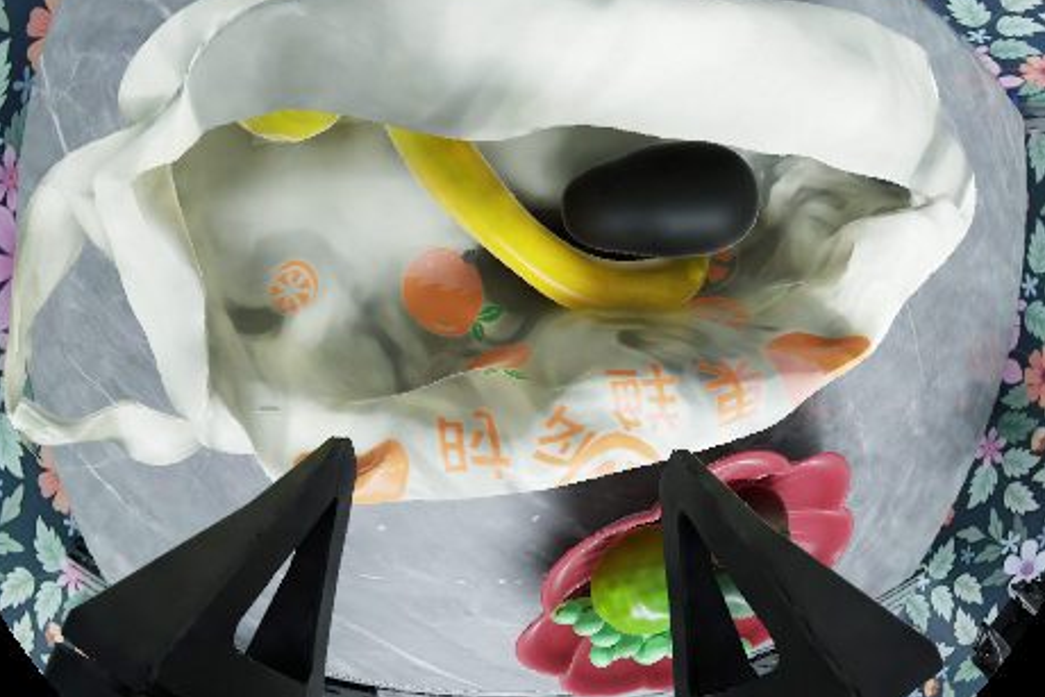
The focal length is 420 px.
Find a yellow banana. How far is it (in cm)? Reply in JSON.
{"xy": [485, 200], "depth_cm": 16.8}
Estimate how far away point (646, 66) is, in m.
0.085
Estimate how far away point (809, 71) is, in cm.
8.3
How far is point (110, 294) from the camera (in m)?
0.184
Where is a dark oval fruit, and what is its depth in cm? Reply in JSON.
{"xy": [648, 207], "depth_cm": 15.6}
